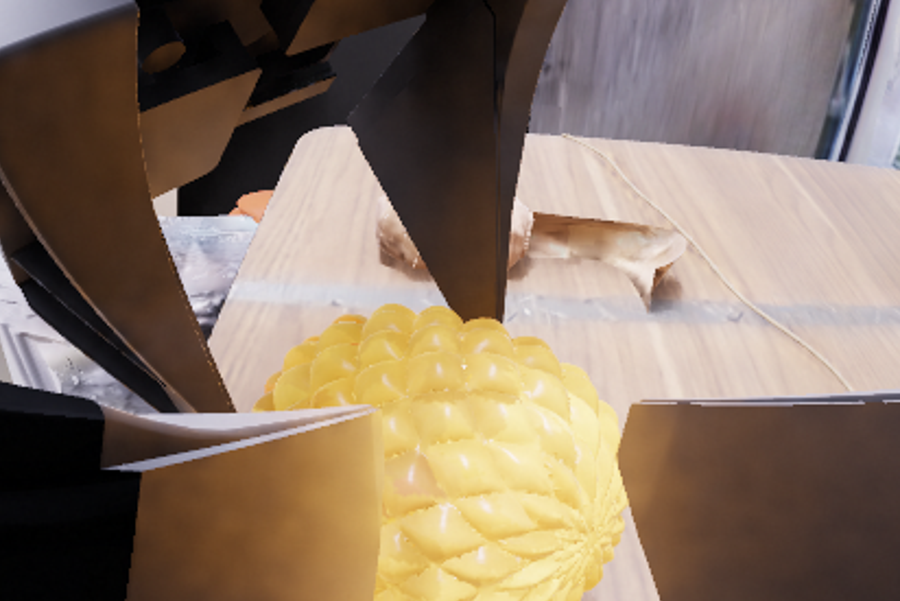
[INFO] side shift to align with pixel (739, 357) (centimetres; count right as positive): 14.7
[INFO] vertical fingertip jog to pixel (422, 97) in wrist frame (centimetres; positive means up): 1.8
[INFO] left or right from the fingertips to pixel (422, 97): left
